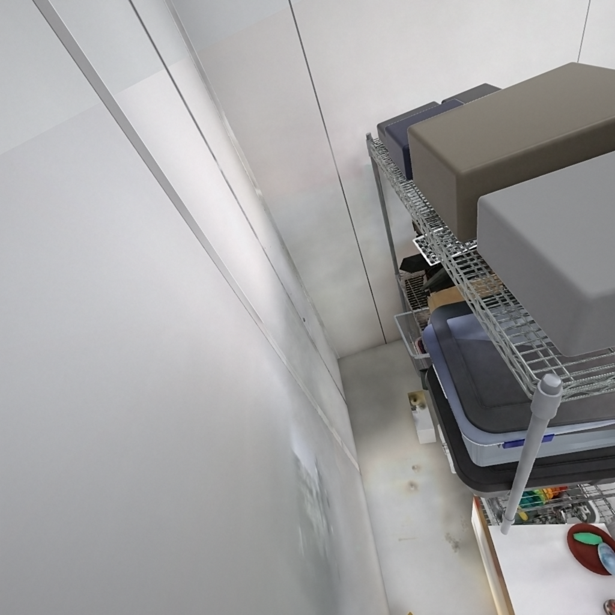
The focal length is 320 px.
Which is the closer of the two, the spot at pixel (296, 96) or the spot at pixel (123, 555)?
The spot at pixel (123, 555) is closer.
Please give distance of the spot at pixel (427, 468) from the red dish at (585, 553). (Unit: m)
Straight line: 0.83 meters.
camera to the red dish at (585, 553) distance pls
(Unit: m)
1.11 meters from the camera.
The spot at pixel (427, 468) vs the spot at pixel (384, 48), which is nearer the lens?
Pretty sure it's the spot at pixel (384, 48).
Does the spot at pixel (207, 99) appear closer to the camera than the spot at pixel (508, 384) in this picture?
no
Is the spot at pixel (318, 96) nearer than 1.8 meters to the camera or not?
yes
